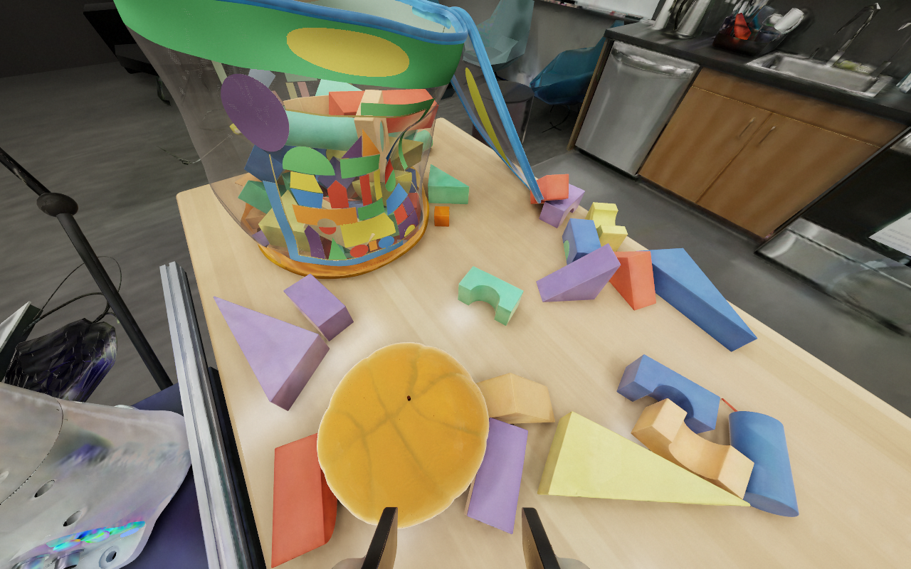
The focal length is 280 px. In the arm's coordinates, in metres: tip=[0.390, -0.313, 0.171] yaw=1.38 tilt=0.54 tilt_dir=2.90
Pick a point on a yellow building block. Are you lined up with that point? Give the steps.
Yellow building block: at (634, 474)
Going straight down, the gripper lands at: (453, 508)
Gap right in the image ≈ 0.153 m
Gap up in the image ≈ 0.024 m
Image right, in the arm's axes = (cos(yaw), sin(yaw)) = (cos(1.38), sin(1.38)) = (0.190, 0.982)
Image up, in the arm's axes = (-sin(yaw), cos(yaw)) = (-0.982, 0.190)
Move = gap right · image right + gap up · image up = 0.153 · (0.190, 0.982) + 0.024 · (-0.982, 0.190) = (0.006, 0.155) m
Target = tip + move = (0.390, -0.313) + (0.006, 0.155) = (0.396, -0.158) m
Distance to move = √(0.006² + 0.155²) = 0.155 m
Lined up (within 0.02 m)? 0.155 ≥ 0.02, so no
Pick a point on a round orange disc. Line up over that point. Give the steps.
Round orange disc: at (418, 427)
Going straight down, the gripper lands at: (453, 508)
Gap right in the image ≈ -0.027 m
Gap up in the image ≈ 0.047 m
Image right, in the arm's axes = (cos(yaw), sin(yaw)) = (cos(1.38), sin(1.38)) = (0.190, 0.982)
Image up, in the arm's axes = (-sin(yaw), cos(yaw)) = (-0.982, 0.190)
Move = gap right · image right + gap up · image up = -0.027 · (0.190, 0.982) + 0.047 · (-0.982, 0.190) = (-0.051, -0.018) m
Target = tip + move = (0.390, -0.313) + (-0.051, -0.018) = (0.339, -0.331) m
Distance to move = √((-0.051)² + (-0.018)²) = 0.054 m
Lined up before moving (within 0.02 m)? 0.054 ≥ 0.02, so no
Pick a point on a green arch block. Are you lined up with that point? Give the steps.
Green arch block: at (501, 297)
Going straight down, the gripper lands at: (453, 508)
Gap right in the image ≈ 0.057 m
Gap up in the image ≈ 0.205 m
Image right, in the arm's axes = (cos(yaw), sin(yaw)) = (cos(1.38), sin(1.38)) = (0.190, 0.982)
Image up, in the arm's axes = (-sin(yaw), cos(yaw)) = (-0.982, 0.190)
Move = gap right · image right + gap up · image up = 0.057 · (0.190, 0.982) + 0.205 · (-0.982, 0.190) = (-0.190, 0.095) m
Target = tip + move = (0.390, -0.313) + (-0.190, 0.095) = (0.200, -0.218) m
Distance to move = √((-0.190)² + 0.095²) = 0.212 m
Lined up (within 0.02 m)? 0.212 ≥ 0.02, so no
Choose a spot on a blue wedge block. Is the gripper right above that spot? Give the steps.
Blue wedge block: at (682, 296)
Going straight down, the gripper lands at: (453, 508)
Gap right in the image ≈ 0.304 m
Gap up in the image ≈ 0.221 m
Image right, in the arm's axes = (cos(yaw), sin(yaw)) = (cos(1.38), sin(1.38)) = (0.190, 0.982)
Image up, in the arm's axes = (-sin(yaw), cos(yaw)) = (-0.982, 0.190)
Move = gap right · image right + gap up · image up = 0.304 · (0.190, 0.982) + 0.221 · (-0.982, 0.190) = (-0.159, 0.341) m
Target = tip + move = (0.390, -0.313) + (-0.159, 0.341) = (0.231, 0.028) m
Distance to move = √((-0.159)² + 0.341²) = 0.376 m
Lined up (within 0.02 m)? 0.376 ≥ 0.02, so no
